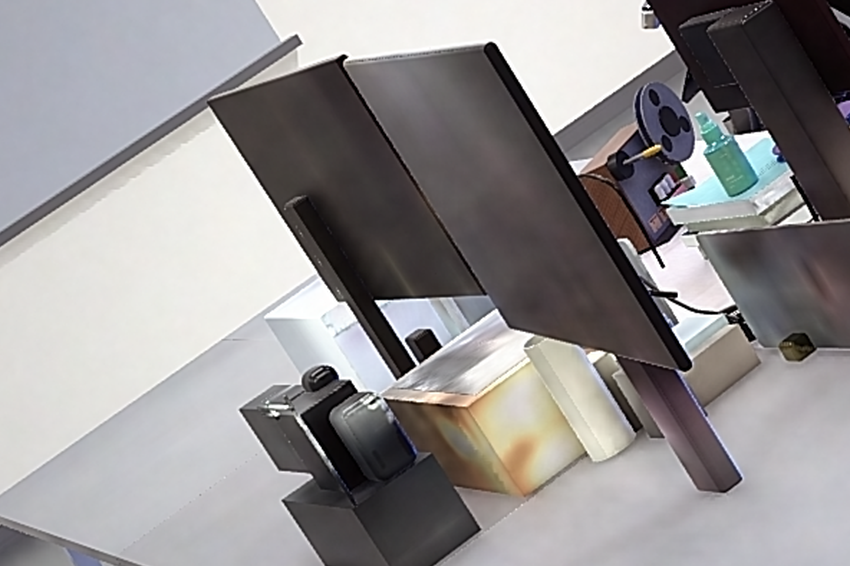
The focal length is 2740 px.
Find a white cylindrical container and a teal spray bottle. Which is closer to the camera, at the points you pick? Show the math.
White cylindrical container: at (602, 424), depth ~ 322.2 cm
Teal spray bottle: at (731, 174), depth ~ 359.7 cm
Depths: 322.2 < 359.7
Closer: white cylindrical container
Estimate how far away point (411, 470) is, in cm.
323.7
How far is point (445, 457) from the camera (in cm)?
347.0
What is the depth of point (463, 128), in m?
2.79
